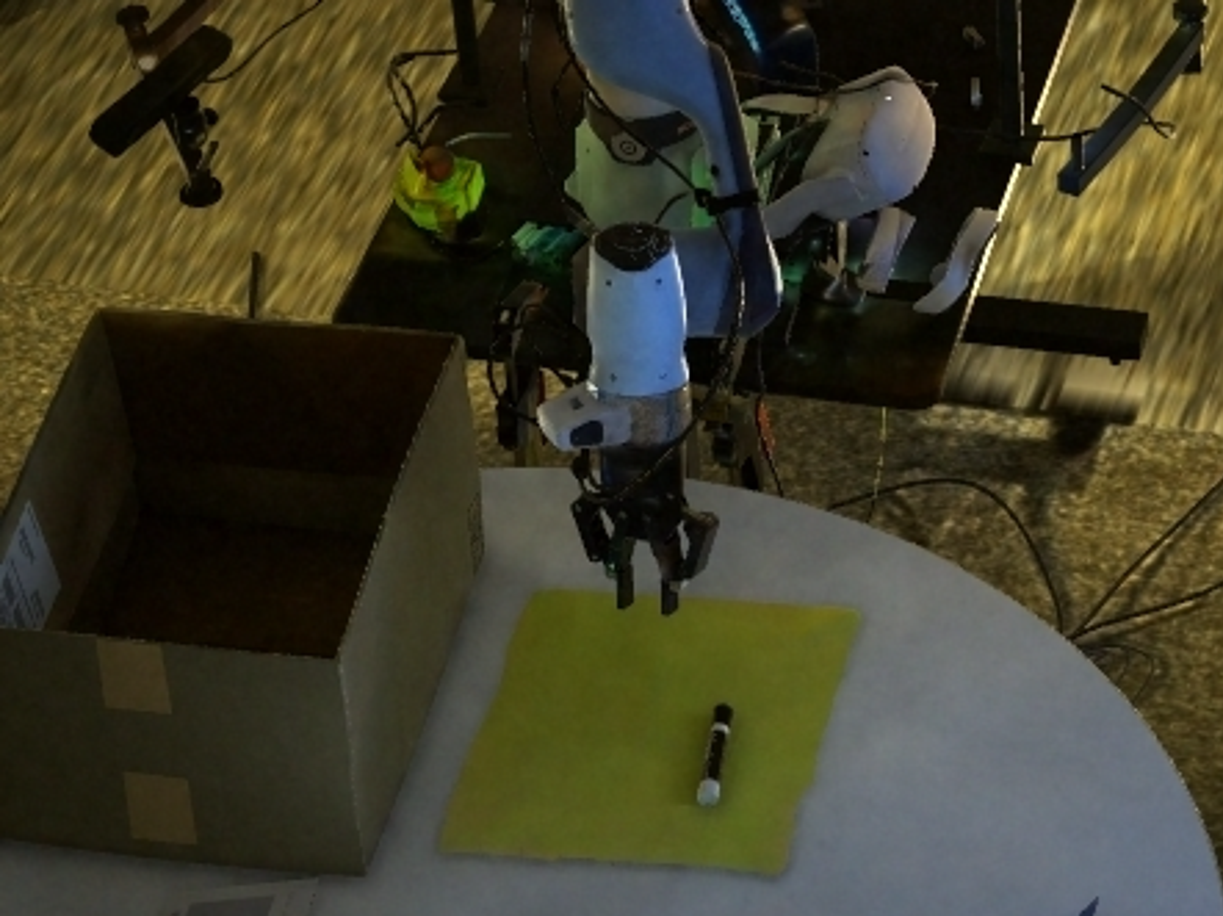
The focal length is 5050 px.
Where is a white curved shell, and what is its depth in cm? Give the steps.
Pixel: (972, 244)
Endpoints: (930, 312), (987, 210)
Size in pixels = sqrt((987 - 930)^2 + (312 - 210)^2) = 117 px
True size ≈ 11.2 cm
Distance = focal length * true size / size in pixels = 5050 * 11.2 / 117 = 483.4 cm
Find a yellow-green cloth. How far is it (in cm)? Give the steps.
Pixel: (615, 781)
Endpoints: (484, 719), (818, 742)
Size in pixels = sqrt((818 - 484)^2 + (742 - 719)^2) = 335 px
True size ≈ 31.1 cm
Distance = focal length * true size / size in pixels = 5050 * 31.1 / 335 = 468.8 cm
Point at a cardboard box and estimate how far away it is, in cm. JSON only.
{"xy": [225, 505], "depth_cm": 487.1}
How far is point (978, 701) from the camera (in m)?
4.618
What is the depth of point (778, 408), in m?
6.106
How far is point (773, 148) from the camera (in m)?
4.875
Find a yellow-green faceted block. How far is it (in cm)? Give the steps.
Pixel: (433, 189)
Endpoints: (392, 195), (484, 195)
Size in pixels = 484 - 392 = 92 px
True size ≈ 9.1 cm
Distance = focal length * true size / size in pixels = 5050 * 9.1 / 92 = 499.5 cm
